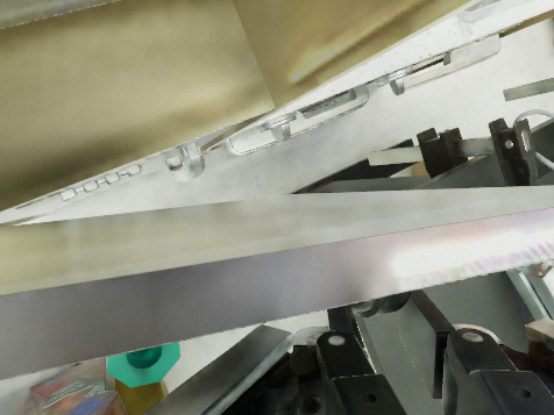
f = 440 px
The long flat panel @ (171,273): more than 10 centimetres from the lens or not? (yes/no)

no

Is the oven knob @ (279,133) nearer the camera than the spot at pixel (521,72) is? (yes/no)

yes

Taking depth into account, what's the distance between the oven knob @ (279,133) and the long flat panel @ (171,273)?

The distance is about 51.3 centimetres.

